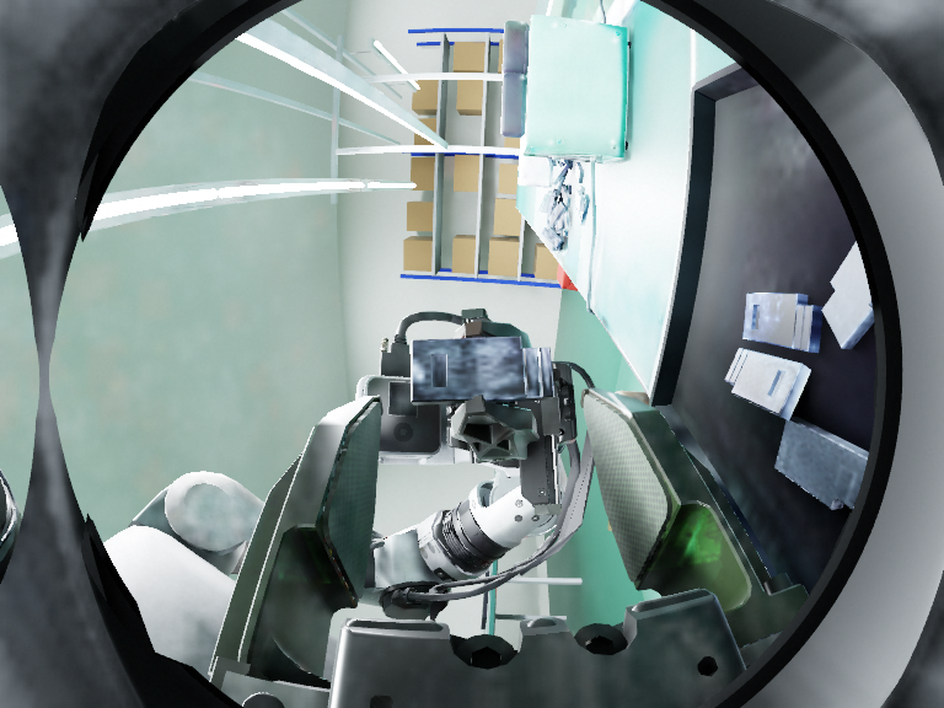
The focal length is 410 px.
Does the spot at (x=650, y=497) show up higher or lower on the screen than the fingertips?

Lower

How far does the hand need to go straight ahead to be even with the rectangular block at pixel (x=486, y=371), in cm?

1.1 centimetres

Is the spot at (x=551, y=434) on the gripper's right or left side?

Right

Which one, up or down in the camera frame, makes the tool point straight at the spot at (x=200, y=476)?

Down

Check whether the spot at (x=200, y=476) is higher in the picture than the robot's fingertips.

No

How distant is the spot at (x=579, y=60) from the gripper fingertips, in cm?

33.9 centimetres

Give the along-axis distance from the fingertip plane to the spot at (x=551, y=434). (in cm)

5.2 centimetres

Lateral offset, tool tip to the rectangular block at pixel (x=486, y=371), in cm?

Right: 0.1 centimetres

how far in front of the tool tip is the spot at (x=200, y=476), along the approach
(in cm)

9.2 centimetres

